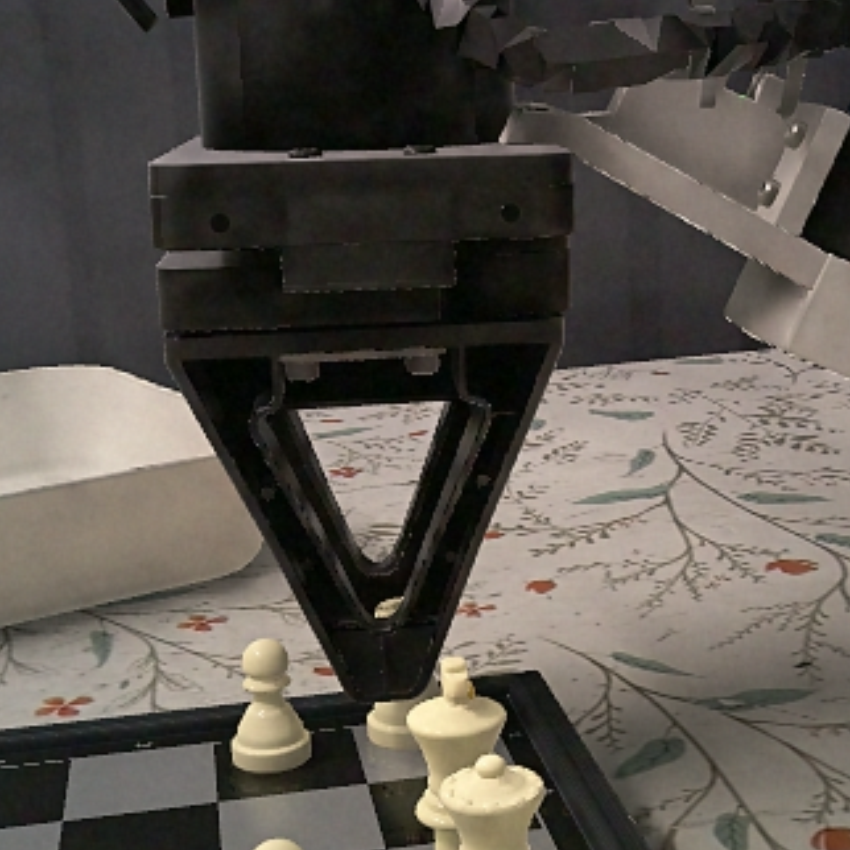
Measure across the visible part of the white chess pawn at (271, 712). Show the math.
Physical size ≈ 2.5 cm
Endpoints: (271, 639), (271, 772)
Apparent size = 772 − 639 = 133 px
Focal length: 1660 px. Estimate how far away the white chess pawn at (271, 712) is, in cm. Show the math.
Depth = focal length × physical size ÷ apparent size = 1660 × 2.5 ÷ 133 = 31.2 cm
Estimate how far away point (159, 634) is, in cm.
45.8
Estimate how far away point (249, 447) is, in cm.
29.6
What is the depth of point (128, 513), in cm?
46.9
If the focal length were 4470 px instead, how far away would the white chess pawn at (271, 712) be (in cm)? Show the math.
Depth = focal length × physical size ÷ apparent size = 4470 × 2.5 ÷ 133 = 84.0 cm
